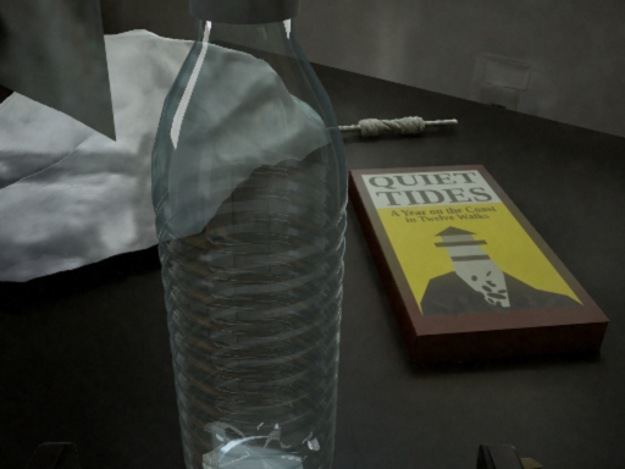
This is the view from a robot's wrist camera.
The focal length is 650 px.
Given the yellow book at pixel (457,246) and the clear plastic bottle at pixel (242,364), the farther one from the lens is the yellow book.
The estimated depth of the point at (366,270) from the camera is 40.4 centimetres.
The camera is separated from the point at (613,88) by 95.1 centimetres.
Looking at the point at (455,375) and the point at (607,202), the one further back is the point at (607,202).
